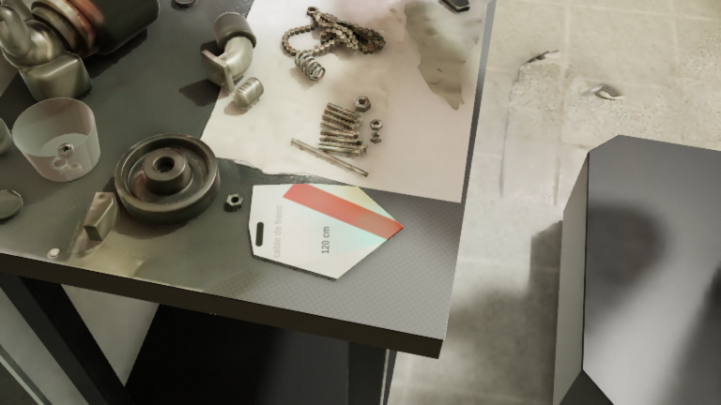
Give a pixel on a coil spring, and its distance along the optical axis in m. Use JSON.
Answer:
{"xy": [309, 59], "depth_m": 0.785}

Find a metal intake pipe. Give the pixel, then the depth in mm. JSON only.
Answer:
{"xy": [236, 62], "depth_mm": 768}

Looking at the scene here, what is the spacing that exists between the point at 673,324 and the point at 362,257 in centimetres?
81.5

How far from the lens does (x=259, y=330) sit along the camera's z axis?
1.268m

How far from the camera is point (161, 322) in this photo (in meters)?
1.274

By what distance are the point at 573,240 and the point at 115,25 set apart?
102.1 centimetres

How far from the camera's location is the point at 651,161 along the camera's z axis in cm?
146.7

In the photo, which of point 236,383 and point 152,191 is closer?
point 152,191

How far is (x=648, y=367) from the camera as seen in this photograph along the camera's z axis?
1.204 meters

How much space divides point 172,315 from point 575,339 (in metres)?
0.710

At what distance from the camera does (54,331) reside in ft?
2.843

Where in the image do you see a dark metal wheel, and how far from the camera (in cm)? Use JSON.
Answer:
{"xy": [156, 196], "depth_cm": 67.9}

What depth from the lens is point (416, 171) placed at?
0.721 meters

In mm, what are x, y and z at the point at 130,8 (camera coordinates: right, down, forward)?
(-241, -204, 768)

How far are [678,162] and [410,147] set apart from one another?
3.070ft

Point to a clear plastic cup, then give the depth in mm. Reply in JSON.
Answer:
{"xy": [29, 133], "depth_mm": 708}

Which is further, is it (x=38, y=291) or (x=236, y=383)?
(x=236, y=383)

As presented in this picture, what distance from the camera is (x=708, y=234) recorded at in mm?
1364

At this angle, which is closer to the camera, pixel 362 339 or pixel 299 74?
pixel 362 339

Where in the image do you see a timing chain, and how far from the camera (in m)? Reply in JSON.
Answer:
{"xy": [335, 25], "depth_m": 0.818}

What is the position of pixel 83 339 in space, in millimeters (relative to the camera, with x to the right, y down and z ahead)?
(-354, 176, 933)

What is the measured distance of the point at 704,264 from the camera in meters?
1.324

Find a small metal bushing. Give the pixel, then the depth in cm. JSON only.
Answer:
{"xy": [243, 97], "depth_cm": 74.9}
